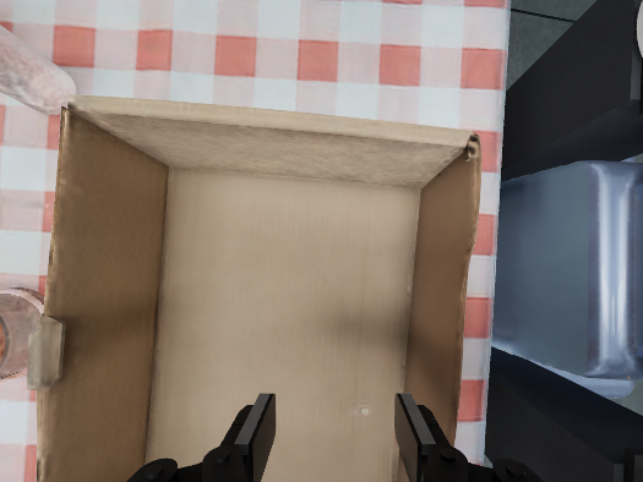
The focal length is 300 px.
**How far is point [282, 268] from me, looking through this camera? Reply in plain English.**
Looking through the camera, point [282, 268] is about 28.7 cm away.

**Figure out the depth difference between point [407, 263] and the closer point [168, 107]
Reply in plain English.**
The camera's distance to point [407, 263] is greater than its distance to point [168, 107] by 8.5 cm.

**Estimate the distance from the camera to point [479, 448]. Reply in plain English.**
The distance from the camera to point [479, 448] is 26.8 cm.

**Is the separation between point [320, 171] and the camera under 55 cm?**
yes

**camera to point [154, 202] distance pls
Reply in plain English.**
By my estimate, point [154, 202] is 28.1 cm from the camera.

**Find the distance between point [413, 326] and the camera. Reply in plain English.**
Looking through the camera, point [413, 326] is about 26.5 cm away.

**If you measured straight from point [479, 448] to point [168, 107] with a ruler, what would you get? Reply in plain English.**
The distance of point [479, 448] from point [168, 107] is about 38.4 cm.

